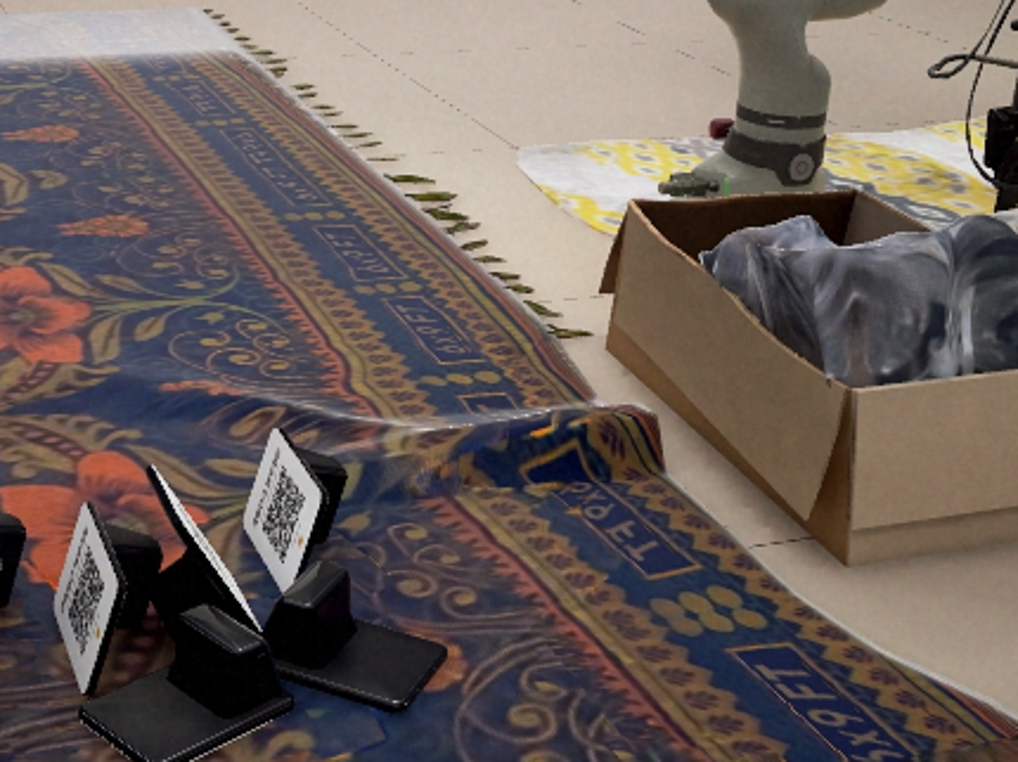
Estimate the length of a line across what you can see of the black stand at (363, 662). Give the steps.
Real span ≈ 12.8 cm
Edge pixels: (279, 596), (413, 702)
Span in pixels = √((413 - 279)² + (702 - 596)²) = 171 px
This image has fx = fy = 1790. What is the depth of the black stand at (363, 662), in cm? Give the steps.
Depth = focal length · real span / span in pixels = 1790 · 12.8 / 171 = 134.0 cm
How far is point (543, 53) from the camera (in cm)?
331.4
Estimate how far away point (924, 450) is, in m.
1.55
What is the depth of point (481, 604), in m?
1.48
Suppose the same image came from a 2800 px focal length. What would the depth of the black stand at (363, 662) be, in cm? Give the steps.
Depth = focal length · real span / span in pixels = 2800 · 12.8 / 171 = 209.6 cm
